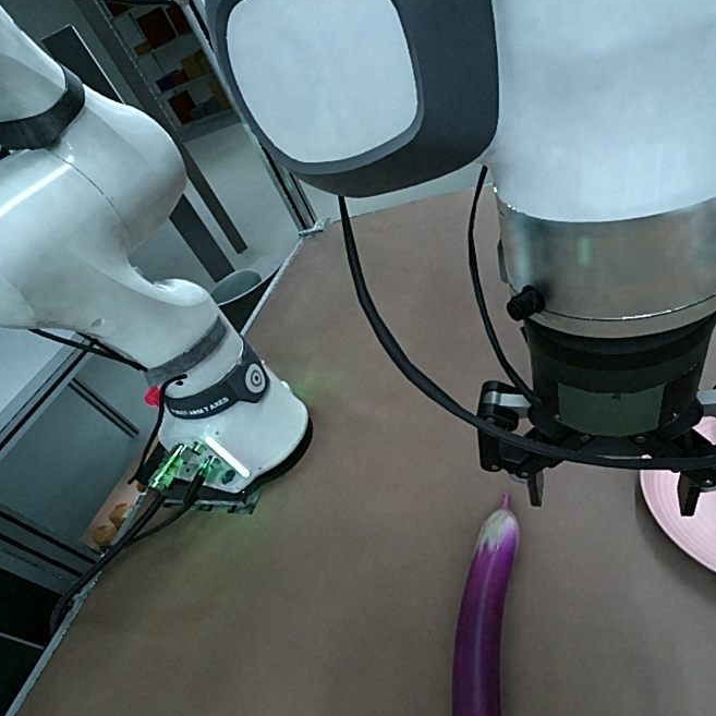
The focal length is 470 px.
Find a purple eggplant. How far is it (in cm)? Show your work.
Pixel: (471, 660)
Edge pixels: (453, 648), (501, 651)
Apparent size = √((501 − 453)² + (651 − 648)²) = 48 px
Real size ≈ 3.8 cm
Distance from the camera = focal length × real size ÷ apparent size = 470 × 3.8 ÷ 48 = 37.2 cm
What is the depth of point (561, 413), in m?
0.221
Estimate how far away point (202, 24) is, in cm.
82.9
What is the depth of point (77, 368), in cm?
121.5
